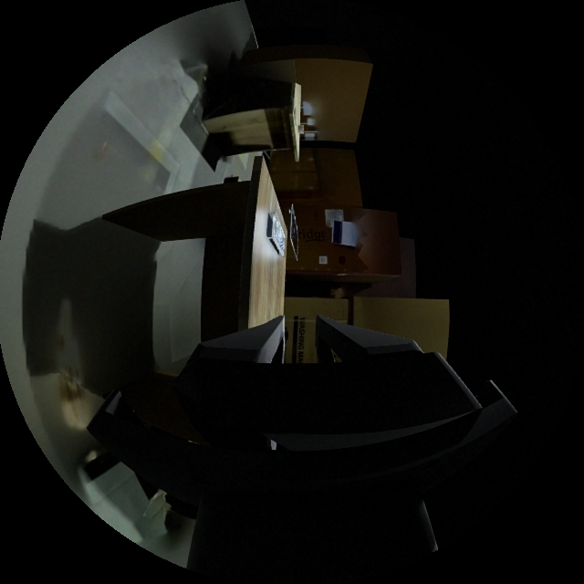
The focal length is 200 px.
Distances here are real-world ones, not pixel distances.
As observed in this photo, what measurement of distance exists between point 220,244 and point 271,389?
104.3 cm

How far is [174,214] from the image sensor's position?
676 mm

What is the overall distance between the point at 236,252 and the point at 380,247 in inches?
45.43

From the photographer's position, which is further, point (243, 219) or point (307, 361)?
point (307, 361)

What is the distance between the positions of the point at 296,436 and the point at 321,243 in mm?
1614

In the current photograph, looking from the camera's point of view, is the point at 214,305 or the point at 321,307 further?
the point at 321,307

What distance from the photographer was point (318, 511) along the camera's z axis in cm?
1.8

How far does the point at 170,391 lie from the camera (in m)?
0.79

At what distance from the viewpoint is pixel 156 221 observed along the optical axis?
71.8 centimetres

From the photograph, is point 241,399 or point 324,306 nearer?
point 241,399

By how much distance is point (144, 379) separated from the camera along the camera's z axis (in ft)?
2.78

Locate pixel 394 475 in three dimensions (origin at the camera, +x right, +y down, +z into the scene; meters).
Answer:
(0.017, 0.030, 0.021)

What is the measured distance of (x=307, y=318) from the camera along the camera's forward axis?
1541mm

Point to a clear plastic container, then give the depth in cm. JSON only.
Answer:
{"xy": [278, 221], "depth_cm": 57.2}

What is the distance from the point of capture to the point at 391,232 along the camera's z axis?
1531 mm

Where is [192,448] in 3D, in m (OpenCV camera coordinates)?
(-0.016, 0.026, 0.024)

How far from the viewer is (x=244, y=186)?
1.681ft

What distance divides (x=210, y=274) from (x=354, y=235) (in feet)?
3.75
